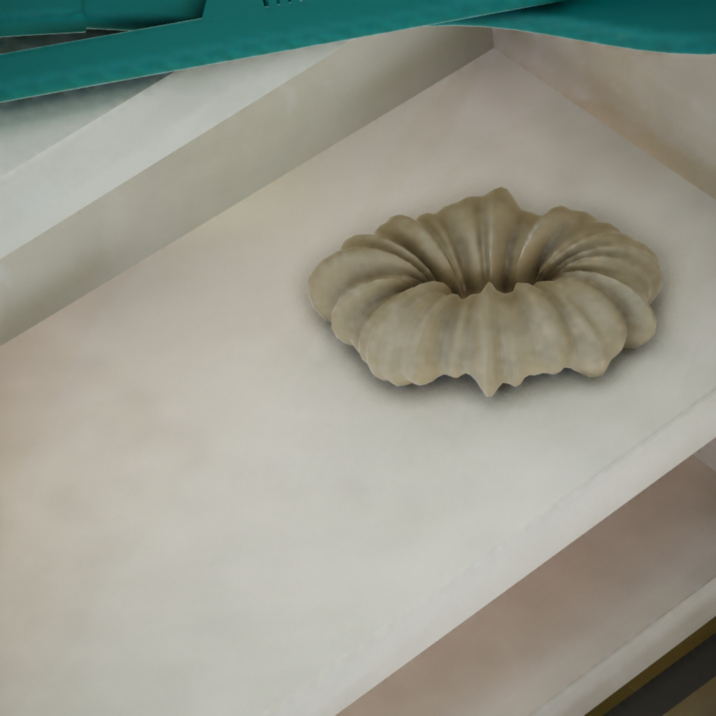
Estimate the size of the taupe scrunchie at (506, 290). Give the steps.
Actual size: about 7.1 cm
Edge pixels: (331, 322), (658, 261)
Apparent size = sqrt((658 - 331)^2 + (322 - 261)^2) = 333 px
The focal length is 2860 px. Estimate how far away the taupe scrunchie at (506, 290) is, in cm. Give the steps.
Distance = focal length * actual size / apparent size = 2860 * 7.1 / 333 = 61.0 cm
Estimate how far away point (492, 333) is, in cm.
59.2
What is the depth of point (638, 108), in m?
0.648
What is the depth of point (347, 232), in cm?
64.7
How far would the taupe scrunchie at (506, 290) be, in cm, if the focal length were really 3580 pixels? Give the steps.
Distance = focal length * actual size / apparent size = 3580 * 7.1 / 333 = 76.3 cm
